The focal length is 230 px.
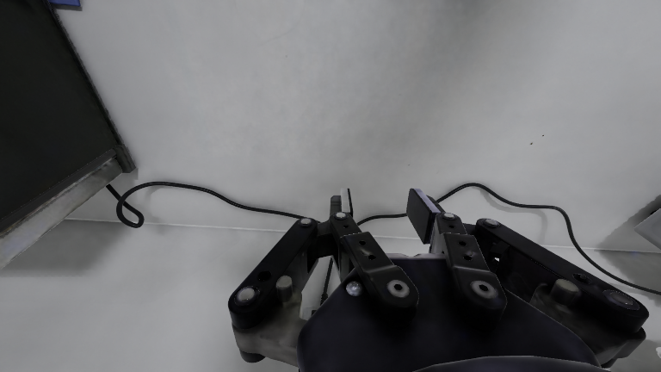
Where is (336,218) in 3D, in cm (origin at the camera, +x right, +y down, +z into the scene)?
(0.3, 1.7, 11.9)

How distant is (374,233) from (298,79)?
1.183 feet

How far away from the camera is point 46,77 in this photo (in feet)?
0.852

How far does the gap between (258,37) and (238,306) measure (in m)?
0.316

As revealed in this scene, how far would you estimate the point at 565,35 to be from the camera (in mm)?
296

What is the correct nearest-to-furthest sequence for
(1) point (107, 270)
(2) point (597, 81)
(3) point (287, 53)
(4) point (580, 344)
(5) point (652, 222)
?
(4) point (580, 344) < (3) point (287, 53) < (2) point (597, 81) < (1) point (107, 270) < (5) point (652, 222)

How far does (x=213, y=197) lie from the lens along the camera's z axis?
444 mm

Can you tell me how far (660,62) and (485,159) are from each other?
0.784 ft

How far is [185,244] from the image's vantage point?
0.451 m

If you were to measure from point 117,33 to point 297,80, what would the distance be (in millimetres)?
221

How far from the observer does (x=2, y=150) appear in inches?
8.85

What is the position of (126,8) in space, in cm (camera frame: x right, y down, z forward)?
(-23.7, -20.6, 26.5)

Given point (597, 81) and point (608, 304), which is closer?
point (608, 304)

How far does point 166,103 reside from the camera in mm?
333

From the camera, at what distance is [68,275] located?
380 mm

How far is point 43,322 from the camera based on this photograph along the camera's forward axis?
32.5 centimetres

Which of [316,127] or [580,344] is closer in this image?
[580,344]

